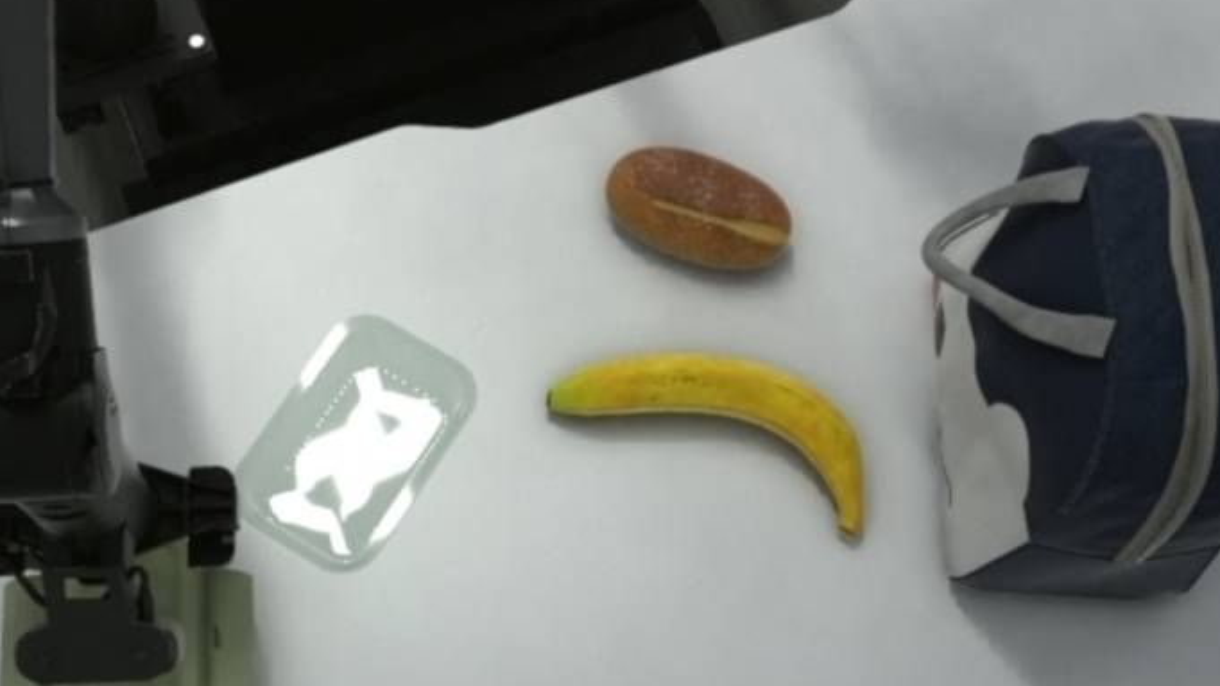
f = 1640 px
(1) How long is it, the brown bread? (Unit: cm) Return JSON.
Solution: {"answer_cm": 11.8}
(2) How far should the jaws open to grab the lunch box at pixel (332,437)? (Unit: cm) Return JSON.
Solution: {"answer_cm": 9.9}
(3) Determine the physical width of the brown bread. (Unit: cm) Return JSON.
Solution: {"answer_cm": 6.5}
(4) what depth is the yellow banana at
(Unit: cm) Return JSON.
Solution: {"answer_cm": 98.2}
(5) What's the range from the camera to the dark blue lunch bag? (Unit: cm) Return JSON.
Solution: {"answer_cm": 81.8}
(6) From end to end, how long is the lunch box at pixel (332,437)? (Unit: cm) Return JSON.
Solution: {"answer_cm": 15.0}
